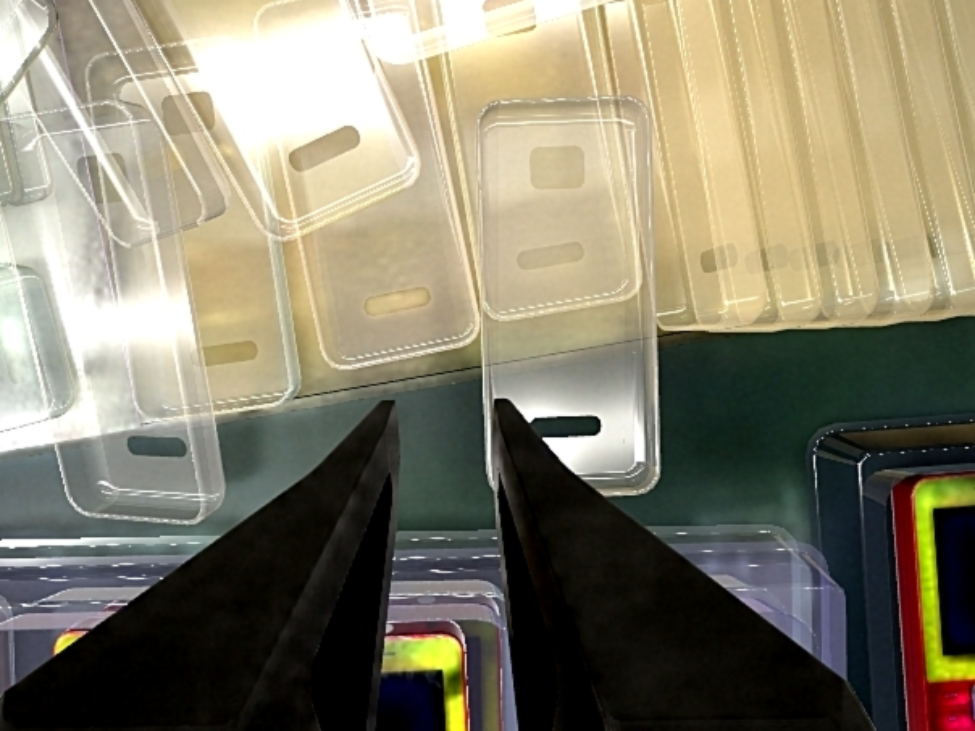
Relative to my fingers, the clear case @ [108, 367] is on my left.
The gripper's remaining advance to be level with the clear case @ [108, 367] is 0.06 m.
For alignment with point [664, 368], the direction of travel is right.
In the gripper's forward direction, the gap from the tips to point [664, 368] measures 0.07 m.
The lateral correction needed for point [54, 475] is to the left.
